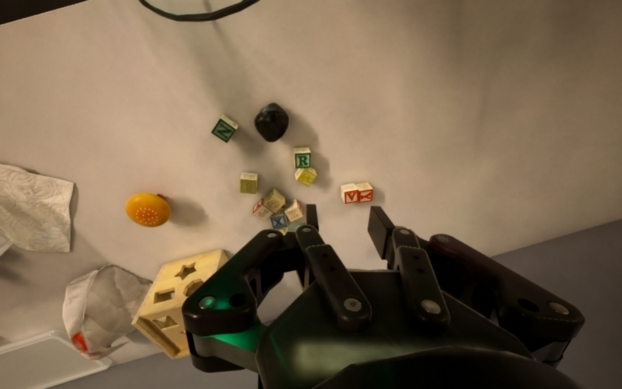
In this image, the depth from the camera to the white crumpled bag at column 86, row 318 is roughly 56 centimetres.
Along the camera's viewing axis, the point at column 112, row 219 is 46 centimetres out.
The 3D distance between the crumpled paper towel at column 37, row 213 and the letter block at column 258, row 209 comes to 40 centimetres.
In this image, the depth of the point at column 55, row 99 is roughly 35 centimetres.
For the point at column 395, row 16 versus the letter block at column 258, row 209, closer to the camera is the point at column 395, row 16.
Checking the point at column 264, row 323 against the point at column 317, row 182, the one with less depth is the point at column 317, row 182.
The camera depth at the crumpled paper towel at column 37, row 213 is 43 centimetres.
